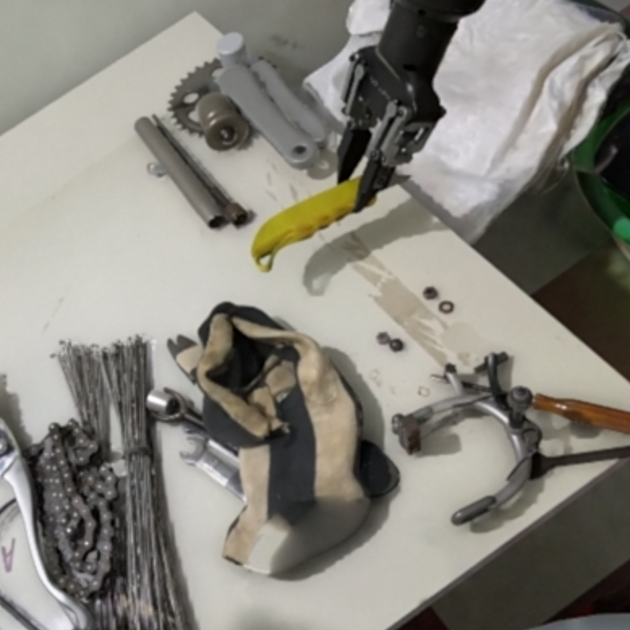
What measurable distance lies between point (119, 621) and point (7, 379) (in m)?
0.269

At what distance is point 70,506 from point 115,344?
0.526 feet

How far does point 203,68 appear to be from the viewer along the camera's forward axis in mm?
911

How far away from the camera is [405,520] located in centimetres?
59.4

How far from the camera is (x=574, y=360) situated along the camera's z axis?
64.0cm

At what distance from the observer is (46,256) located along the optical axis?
80.3 centimetres

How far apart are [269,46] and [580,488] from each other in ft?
2.524

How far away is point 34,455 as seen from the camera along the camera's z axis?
67.2cm

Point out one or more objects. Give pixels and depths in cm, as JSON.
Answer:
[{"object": "silver bicycle brake caliper", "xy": [408, 441], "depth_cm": 59.2}]

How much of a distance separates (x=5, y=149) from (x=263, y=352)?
474 mm

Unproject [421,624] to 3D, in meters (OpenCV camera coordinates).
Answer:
(0.112, 0.335, 0.882)

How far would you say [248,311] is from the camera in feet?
2.212

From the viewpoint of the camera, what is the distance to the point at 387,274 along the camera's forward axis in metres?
0.713

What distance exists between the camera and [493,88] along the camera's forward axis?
0.888 meters

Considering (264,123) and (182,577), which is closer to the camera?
(182,577)

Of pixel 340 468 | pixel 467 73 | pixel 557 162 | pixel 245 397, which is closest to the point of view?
pixel 340 468

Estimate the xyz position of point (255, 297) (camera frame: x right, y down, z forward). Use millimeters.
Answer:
(-57, -16, 726)

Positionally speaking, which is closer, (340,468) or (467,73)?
(340,468)
